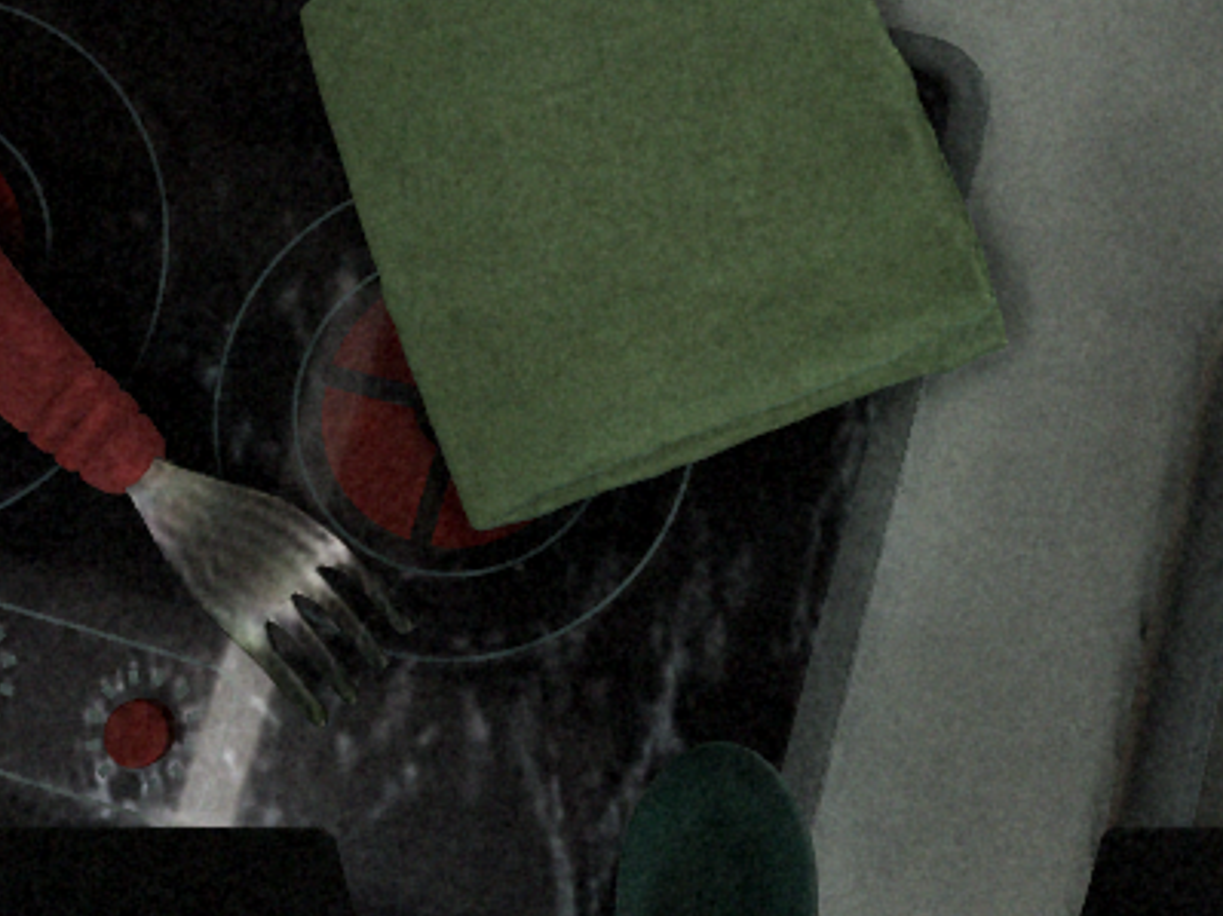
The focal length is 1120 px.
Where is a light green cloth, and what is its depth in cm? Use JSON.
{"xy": [593, 173], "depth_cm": 20.7}
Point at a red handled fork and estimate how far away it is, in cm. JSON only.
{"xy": [22, 375], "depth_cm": 19.6}
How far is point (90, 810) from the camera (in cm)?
20.2
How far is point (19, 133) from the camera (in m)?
0.218
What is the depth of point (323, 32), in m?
0.212
